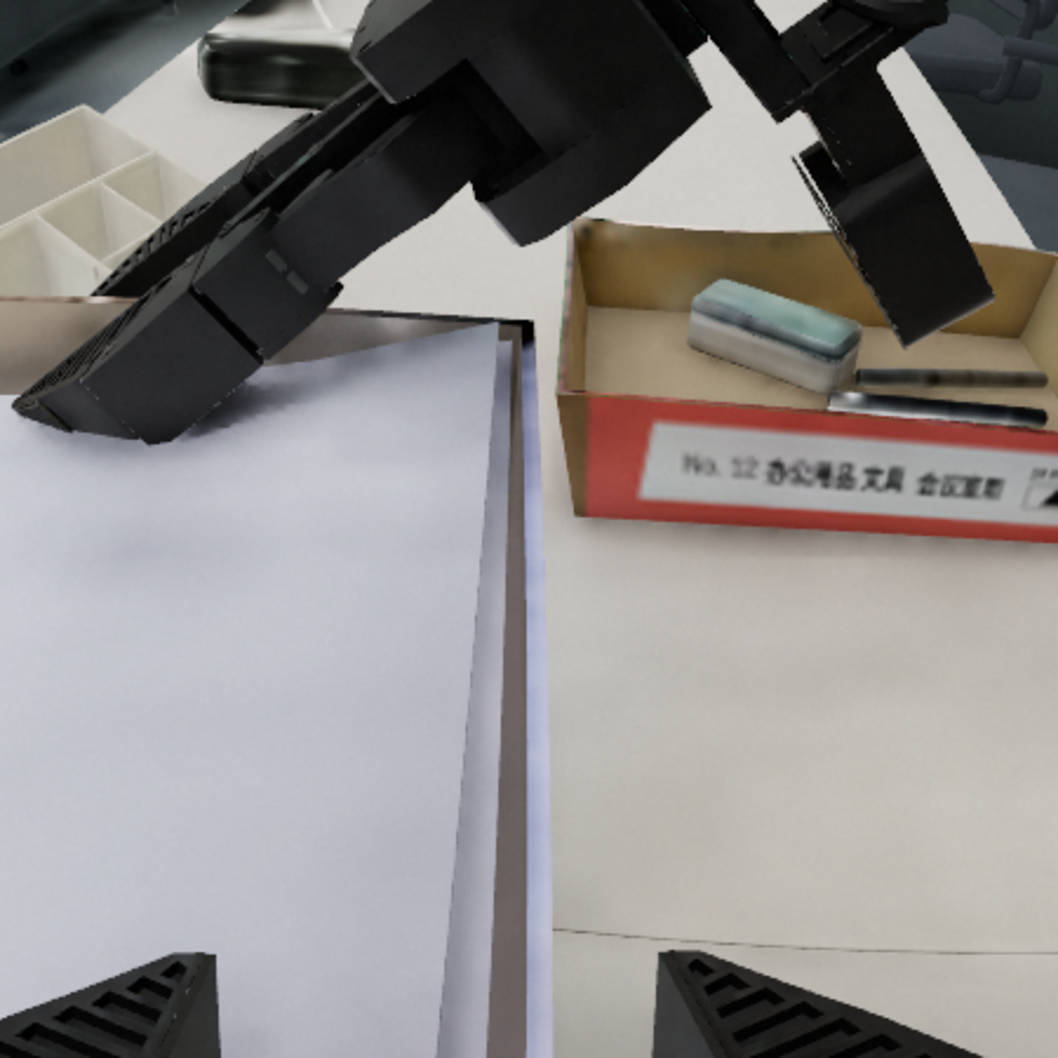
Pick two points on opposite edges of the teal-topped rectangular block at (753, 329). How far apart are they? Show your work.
Real size ≈ 10.5 cm
Endpoints: (691, 309), (855, 364)
Apparent size = √((855 - 691)² + (364 - 309)²) = 173 px
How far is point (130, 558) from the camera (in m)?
0.231
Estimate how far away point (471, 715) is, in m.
0.189
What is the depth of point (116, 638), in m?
0.210
